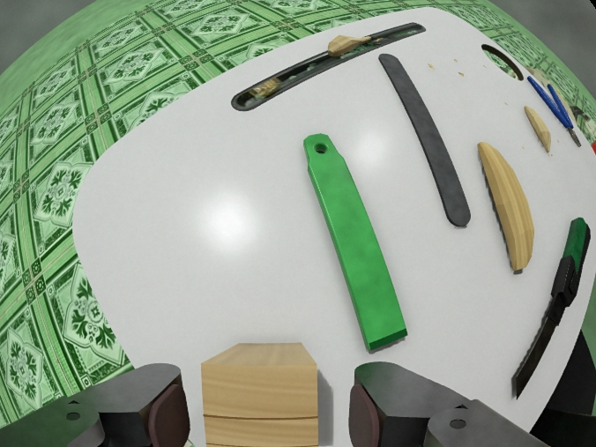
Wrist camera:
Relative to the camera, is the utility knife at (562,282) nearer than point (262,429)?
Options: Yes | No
No
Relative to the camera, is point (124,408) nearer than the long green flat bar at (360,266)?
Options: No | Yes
Yes
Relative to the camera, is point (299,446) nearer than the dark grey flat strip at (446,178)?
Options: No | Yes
Yes
